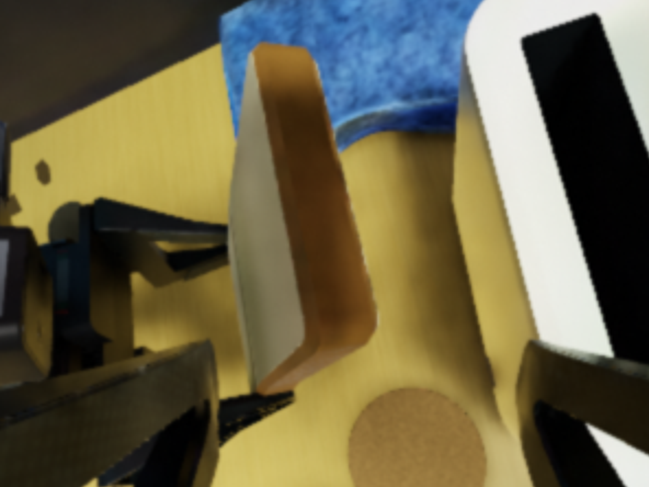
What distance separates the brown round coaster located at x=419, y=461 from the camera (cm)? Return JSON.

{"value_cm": 26.8}

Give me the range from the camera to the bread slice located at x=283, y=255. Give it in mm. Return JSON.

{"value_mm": 107}

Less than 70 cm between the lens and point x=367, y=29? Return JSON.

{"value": true}

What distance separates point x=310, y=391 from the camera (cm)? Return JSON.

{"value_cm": 31.5}

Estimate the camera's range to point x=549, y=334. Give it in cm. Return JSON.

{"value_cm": 13.0}

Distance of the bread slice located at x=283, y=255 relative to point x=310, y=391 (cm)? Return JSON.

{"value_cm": 24.2}

